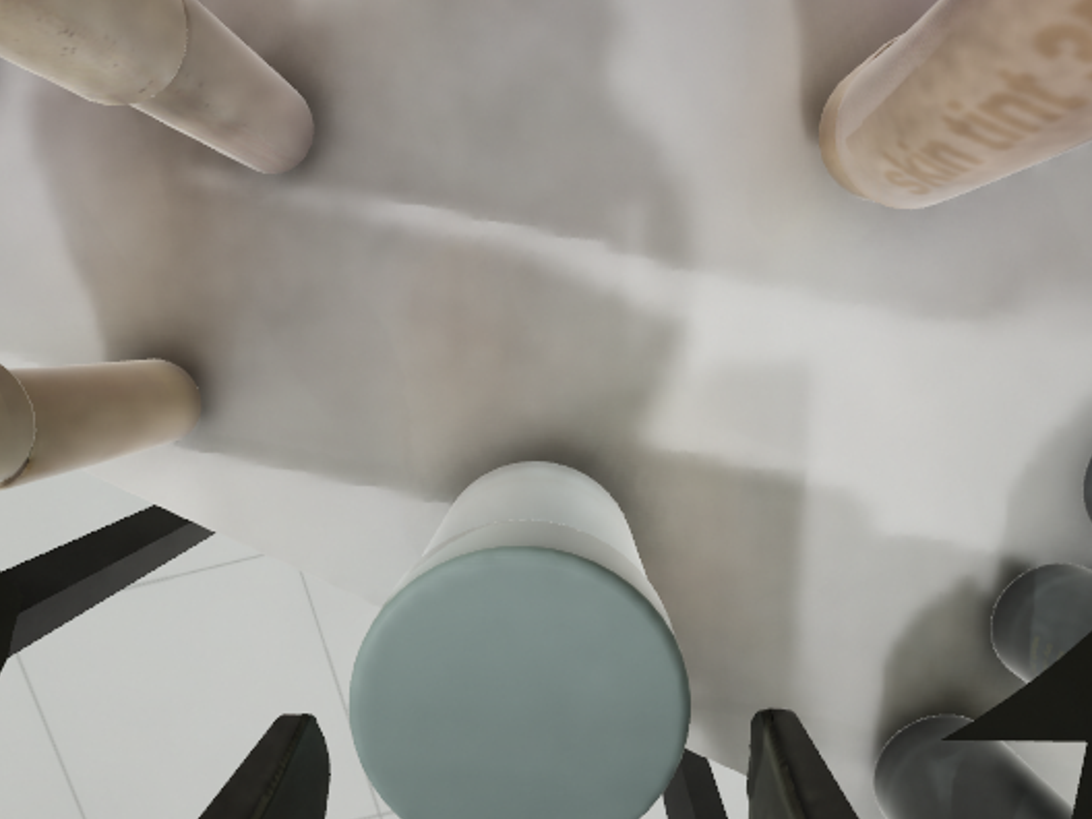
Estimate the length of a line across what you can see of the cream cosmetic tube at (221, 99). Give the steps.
Physical span ≈ 1.5 cm
Endpoints: (200, 141), (249, 47)
Apparent span = √((249 - 200)² + (141 - 47)²) = 106 px
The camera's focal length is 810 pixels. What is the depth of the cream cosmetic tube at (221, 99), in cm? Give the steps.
Distance from the camera = focal length · physical span / apparent span = 810 · 1.5 / 106 = 11.5 cm
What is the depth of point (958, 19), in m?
0.09
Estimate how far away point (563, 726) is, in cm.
9.8
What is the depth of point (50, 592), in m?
0.62
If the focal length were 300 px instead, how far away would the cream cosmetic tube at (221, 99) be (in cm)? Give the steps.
Distance from the camera = focal length · physical span / apparent span = 300 · 1.5 / 106 = 4.2 cm
